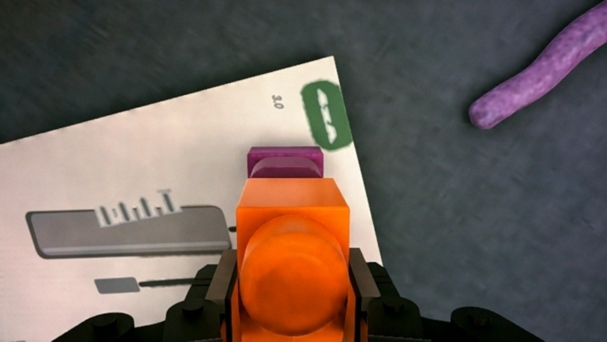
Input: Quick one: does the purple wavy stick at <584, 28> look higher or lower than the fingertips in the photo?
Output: The purple wavy stick at <584, 28> is higher in the photo.
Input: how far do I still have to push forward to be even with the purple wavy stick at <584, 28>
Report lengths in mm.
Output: Looks like 74 millimeters.
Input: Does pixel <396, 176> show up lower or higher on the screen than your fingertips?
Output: Pixel <396, 176> is higher in the photo.
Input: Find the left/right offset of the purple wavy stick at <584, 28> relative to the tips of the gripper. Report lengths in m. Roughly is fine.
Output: It's 0.13 meters right.
